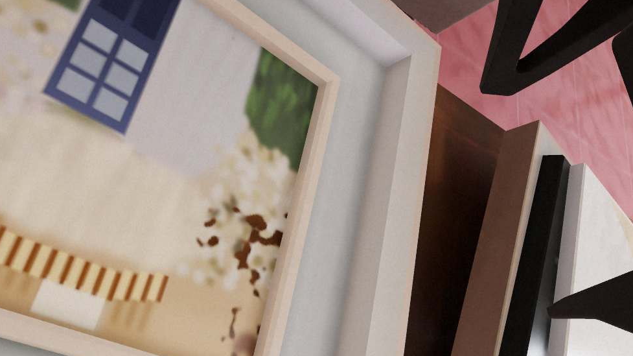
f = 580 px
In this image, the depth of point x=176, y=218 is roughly 20.7 cm.
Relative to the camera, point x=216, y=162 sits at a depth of 22.4 cm.
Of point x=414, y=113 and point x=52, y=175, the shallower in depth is point x=52, y=175.
